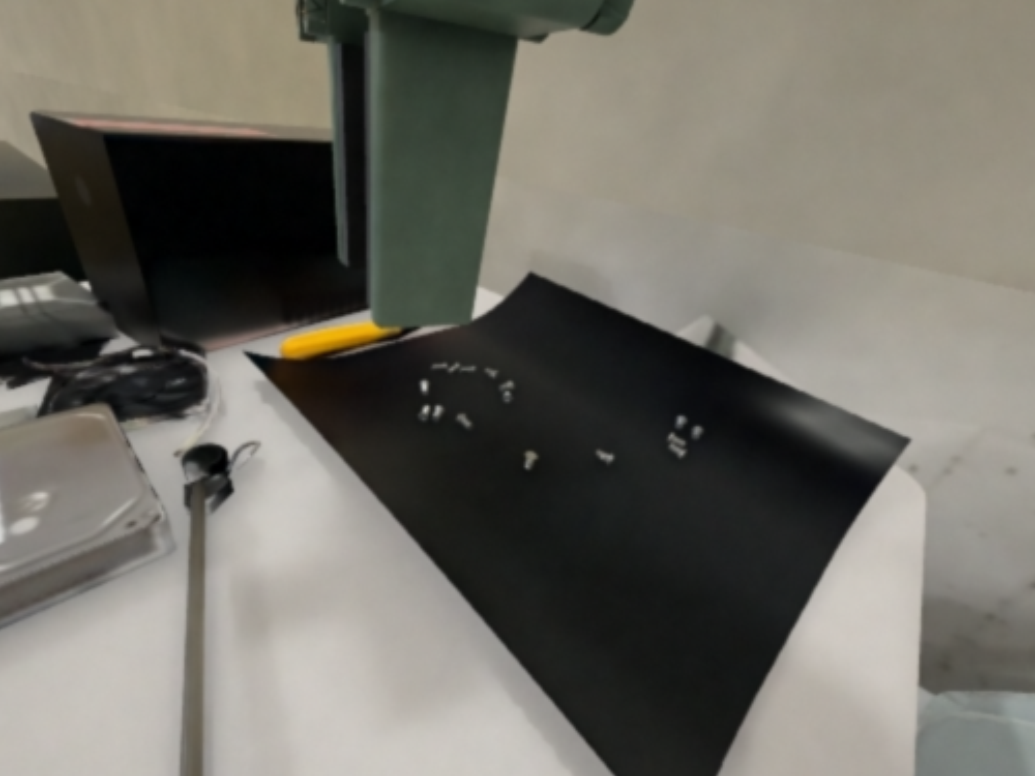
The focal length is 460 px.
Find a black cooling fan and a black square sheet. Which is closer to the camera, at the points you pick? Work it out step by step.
Black cooling fan: pixel (174, 398), depth ≈ 27.5 cm
Black square sheet: pixel (619, 565), depth ≈ 21.4 cm
Compare the depths: 21.4 < 27.5
Closer: black square sheet
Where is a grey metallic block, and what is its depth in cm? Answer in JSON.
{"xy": [73, 313], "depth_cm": 30.5}
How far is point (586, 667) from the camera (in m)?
0.162
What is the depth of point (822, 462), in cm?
27.8
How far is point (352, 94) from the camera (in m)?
0.105
